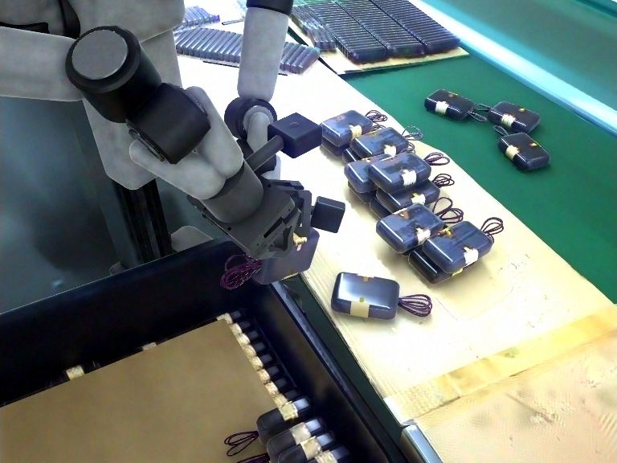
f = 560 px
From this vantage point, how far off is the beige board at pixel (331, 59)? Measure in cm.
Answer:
The camera is separated from the beige board at pixel (331, 59) by 125.3 centimeters.
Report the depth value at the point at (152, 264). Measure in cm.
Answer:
The distance between the camera and the point at (152, 264) comes out to 88.0 centimeters.
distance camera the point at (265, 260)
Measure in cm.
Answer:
The depth at the point at (265, 260) is 63.1 centimeters.
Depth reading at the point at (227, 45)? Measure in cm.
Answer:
The point at (227, 45) appears at a camera distance of 126.7 centimeters.
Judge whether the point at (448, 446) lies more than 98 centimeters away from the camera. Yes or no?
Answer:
No.
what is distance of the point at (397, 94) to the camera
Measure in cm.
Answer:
The estimated depth of the point at (397, 94) from the camera is 118.1 centimeters.
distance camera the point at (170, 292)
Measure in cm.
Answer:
Measured from the camera, the point at (170, 292) is 92.4 centimeters away.
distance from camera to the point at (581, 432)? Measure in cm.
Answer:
The point at (581, 432) is at a depth of 62.2 centimeters.
